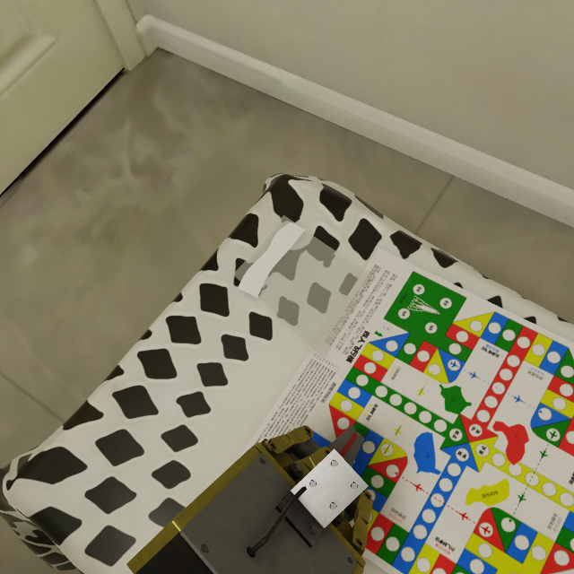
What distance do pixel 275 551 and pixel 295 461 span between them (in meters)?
0.077

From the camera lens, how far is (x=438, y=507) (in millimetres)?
485

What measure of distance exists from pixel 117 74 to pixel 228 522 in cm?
138.4

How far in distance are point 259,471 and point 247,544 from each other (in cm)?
5.1

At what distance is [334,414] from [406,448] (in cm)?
6.6

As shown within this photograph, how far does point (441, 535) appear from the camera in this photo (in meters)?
0.475

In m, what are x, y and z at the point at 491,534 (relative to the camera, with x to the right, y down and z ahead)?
(0.155, 0.187, 0.471)

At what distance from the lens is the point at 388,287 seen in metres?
0.572

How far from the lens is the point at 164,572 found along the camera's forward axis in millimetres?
284

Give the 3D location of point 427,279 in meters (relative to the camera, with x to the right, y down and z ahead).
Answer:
(0.128, -0.007, 0.569)

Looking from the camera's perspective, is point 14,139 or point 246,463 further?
point 14,139

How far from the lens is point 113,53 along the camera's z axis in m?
1.430

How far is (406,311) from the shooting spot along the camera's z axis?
1.838 feet

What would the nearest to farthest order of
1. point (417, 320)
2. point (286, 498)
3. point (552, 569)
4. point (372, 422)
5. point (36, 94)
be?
point (286, 498) → point (552, 569) → point (372, 422) → point (417, 320) → point (36, 94)

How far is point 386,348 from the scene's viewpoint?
0.548 meters

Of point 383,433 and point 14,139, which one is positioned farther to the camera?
point 14,139

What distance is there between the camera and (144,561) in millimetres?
288
